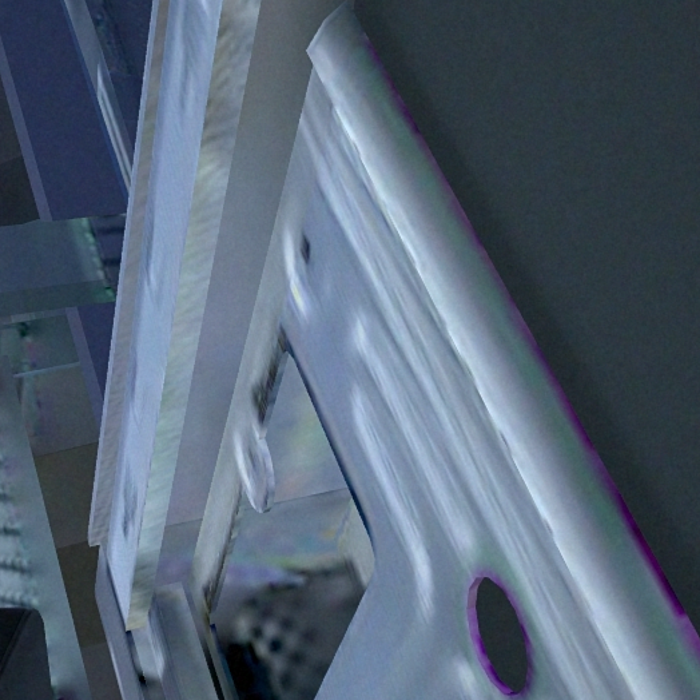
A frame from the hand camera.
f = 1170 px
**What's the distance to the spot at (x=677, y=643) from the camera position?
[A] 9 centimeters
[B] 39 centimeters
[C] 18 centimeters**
A

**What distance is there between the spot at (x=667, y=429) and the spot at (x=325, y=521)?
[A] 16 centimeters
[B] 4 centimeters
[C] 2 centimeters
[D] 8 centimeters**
A

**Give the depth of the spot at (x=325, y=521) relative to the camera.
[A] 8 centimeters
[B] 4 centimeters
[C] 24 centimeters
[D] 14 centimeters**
C

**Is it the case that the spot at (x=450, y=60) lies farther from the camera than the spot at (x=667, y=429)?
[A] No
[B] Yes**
B

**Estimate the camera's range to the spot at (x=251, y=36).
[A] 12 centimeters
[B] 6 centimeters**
A

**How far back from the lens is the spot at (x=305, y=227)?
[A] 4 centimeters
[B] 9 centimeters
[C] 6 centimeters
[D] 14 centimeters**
D

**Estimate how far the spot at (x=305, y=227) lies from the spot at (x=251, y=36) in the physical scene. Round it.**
3 centimeters

